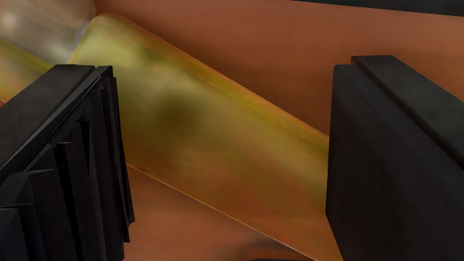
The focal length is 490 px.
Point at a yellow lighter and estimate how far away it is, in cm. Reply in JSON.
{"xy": [228, 164], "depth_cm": 8.2}
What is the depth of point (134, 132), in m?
0.079
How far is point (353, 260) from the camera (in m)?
0.068
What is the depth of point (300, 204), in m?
0.085
